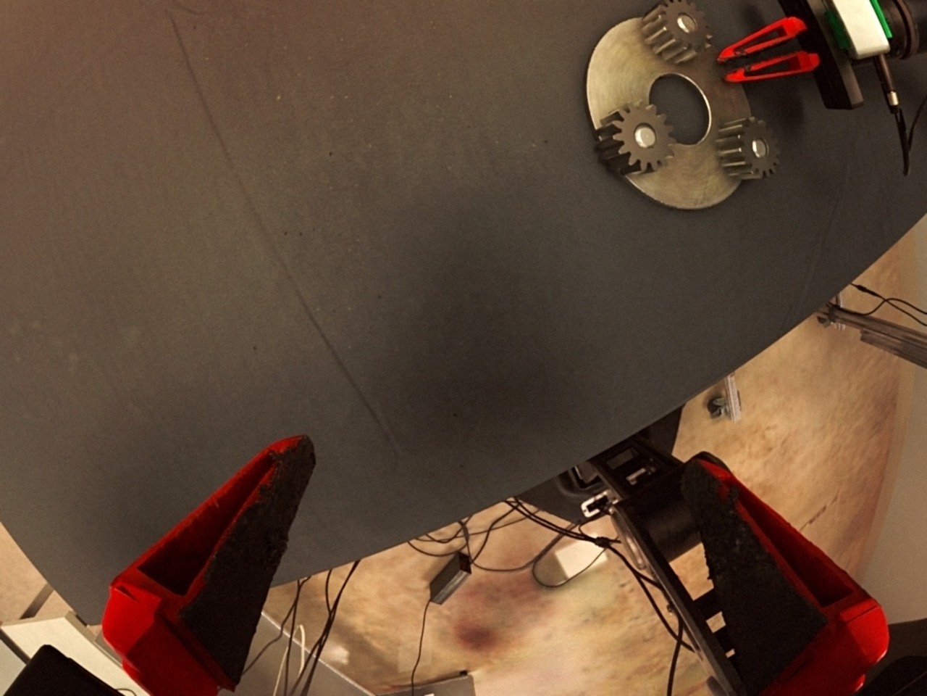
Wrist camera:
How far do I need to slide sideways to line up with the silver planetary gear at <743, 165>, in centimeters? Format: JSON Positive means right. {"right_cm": 16.2}
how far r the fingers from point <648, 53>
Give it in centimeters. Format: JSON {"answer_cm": 26.6}
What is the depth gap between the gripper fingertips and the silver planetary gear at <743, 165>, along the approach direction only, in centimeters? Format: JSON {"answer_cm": 16.8}
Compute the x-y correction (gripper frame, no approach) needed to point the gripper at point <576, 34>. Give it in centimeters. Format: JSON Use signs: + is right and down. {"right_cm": 4.8, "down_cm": -18.0}
